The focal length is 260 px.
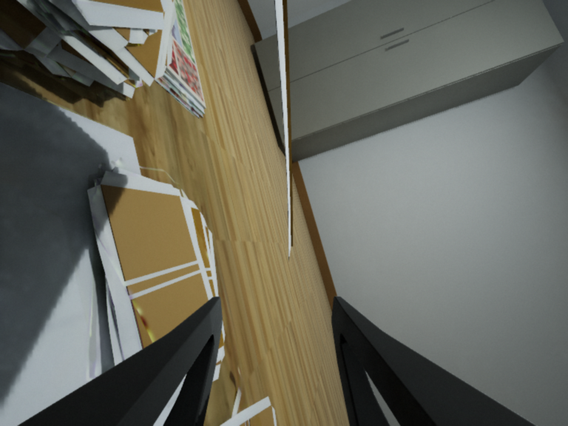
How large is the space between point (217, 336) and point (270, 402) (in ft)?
2.016

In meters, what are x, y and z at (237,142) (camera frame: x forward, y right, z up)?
(0.975, -0.172, 0.262)

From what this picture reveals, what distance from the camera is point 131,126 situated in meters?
0.416

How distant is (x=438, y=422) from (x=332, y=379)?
157.7 cm

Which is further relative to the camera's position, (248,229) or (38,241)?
(248,229)

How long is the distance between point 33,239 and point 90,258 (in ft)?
0.183

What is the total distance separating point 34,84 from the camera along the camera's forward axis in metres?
0.282

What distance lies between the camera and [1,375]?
0.190m

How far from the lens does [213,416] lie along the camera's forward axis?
0.399 metres

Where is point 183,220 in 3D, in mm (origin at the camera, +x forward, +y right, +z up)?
(449, -173, -13)

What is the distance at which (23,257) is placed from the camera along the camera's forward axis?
8.82 inches

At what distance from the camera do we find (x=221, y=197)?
0.678 metres

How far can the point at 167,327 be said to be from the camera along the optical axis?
1.113ft

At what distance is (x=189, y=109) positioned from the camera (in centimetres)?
64.5

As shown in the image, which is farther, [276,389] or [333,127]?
[333,127]

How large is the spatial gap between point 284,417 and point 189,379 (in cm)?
71.6

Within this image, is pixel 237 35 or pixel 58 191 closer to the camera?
pixel 58 191
